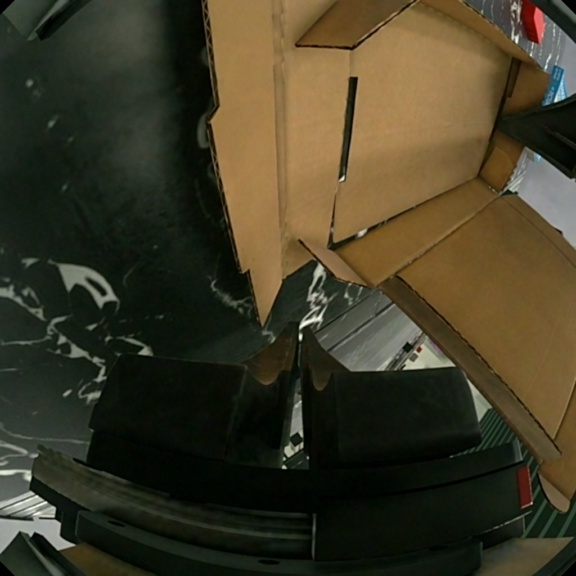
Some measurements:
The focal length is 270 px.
Could you estimate how far the brown cardboard box at (430,85) is from the camera?
A) 3.5 centimeters
B) 2.1 centimeters
C) 9.6 centimeters
D) 5.8 centimeters
Answer:
C) 9.6 centimeters
Which would the camera see as farther away: point (498,491) or point (246,169)?
A) point (498,491)
B) point (246,169)
Answer:
B) point (246,169)
Tell me the distance from the viewpoint to point (186,214).
A) 15.8 centimeters
B) 8.2 centimeters
Answer:
B) 8.2 centimeters
For this image, determine the depth of point (482,52).
A) 9.3 centimeters
B) 19.8 centimeters
Answer:
A) 9.3 centimeters
Please give distance of the brown cardboard box at (430,85) from point (246,169).
A) 3.5 centimeters
B) 6.3 centimeters
C) 11.2 centimeters
D) 19.9 centimeters
Answer:
C) 11.2 centimeters
At what distance from the camera does point (256,202) appear?
A) 7.7 centimeters
B) 12.3 centimeters
Answer:
A) 7.7 centimeters
